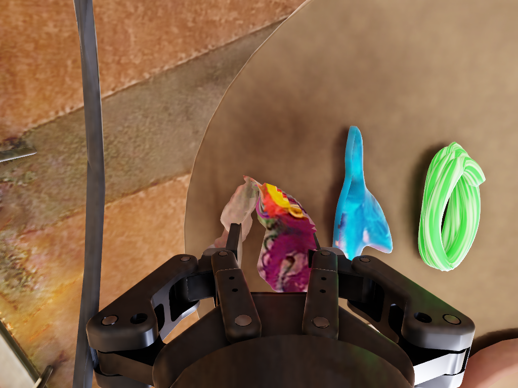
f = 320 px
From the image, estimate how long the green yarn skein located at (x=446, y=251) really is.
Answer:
~9.2 cm
